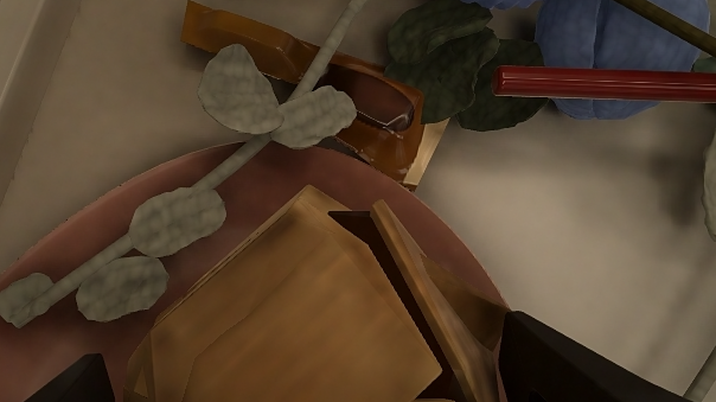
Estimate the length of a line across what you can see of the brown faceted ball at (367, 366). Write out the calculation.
Real size ≈ 6.3 cm
Endpoints: (132, 354), (496, 374)
Apparent size = sqrt((496 - 132)^2 + (374 - 354)^2) = 365 px
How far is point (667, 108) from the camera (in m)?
0.191
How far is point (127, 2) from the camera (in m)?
0.201
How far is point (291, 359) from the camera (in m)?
0.089
